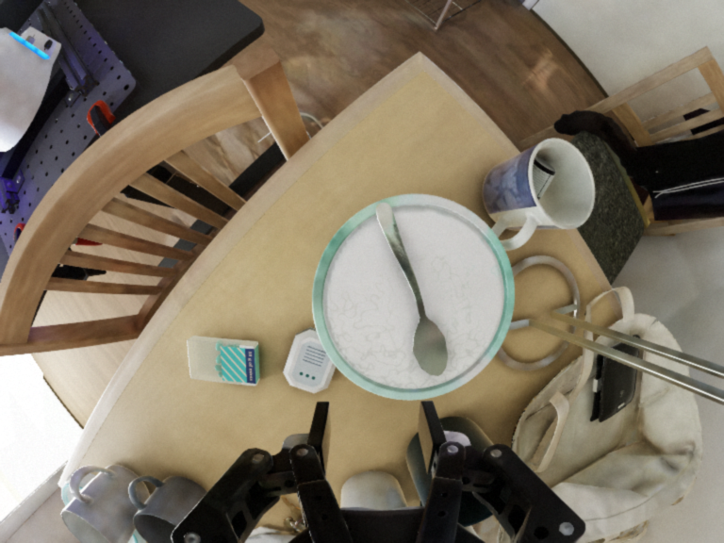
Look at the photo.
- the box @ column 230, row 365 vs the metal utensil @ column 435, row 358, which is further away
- The box.
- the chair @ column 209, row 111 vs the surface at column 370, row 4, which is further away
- The surface at column 370, row 4.
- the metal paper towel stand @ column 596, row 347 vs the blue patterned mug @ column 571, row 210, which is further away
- The blue patterned mug.
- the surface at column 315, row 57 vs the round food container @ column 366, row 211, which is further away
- The surface at column 315, row 57.
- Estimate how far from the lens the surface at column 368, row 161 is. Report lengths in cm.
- ~29.0 centimeters.
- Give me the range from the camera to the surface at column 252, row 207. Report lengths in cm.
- ~28.4 centimeters.
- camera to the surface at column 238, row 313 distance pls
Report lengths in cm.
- ~29.0 centimeters.
